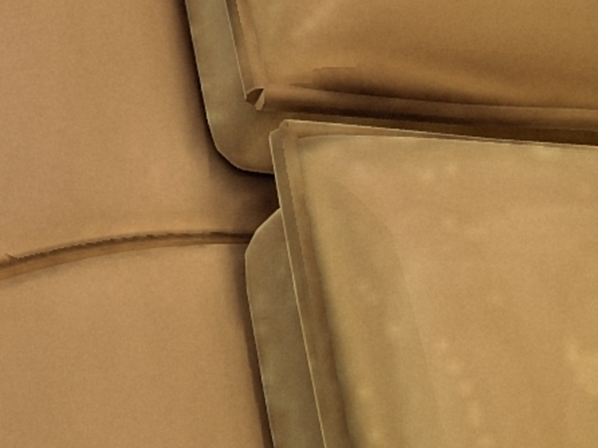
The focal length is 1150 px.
The spot at (87, 302) has a depth from the camera of 15.9 inches.
The spot at (172, 208) has a depth from the camera of 16.4 inches.
The spot at (237, 20) has a depth from the camera of 14.9 inches.
The spot at (472, 299) has a depth from the camera of 12.6 inches.
